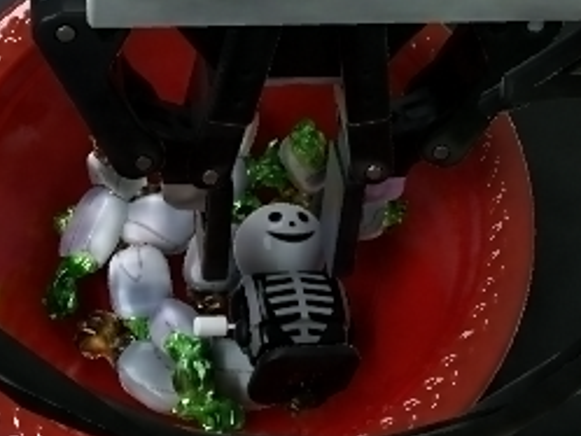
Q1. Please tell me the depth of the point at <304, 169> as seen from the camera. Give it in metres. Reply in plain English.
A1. 0.498 meters.

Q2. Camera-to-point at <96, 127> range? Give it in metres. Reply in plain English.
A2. Estimated at 0.424 meters.

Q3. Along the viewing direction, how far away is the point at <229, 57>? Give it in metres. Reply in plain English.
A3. Looks like 0.410 meters.

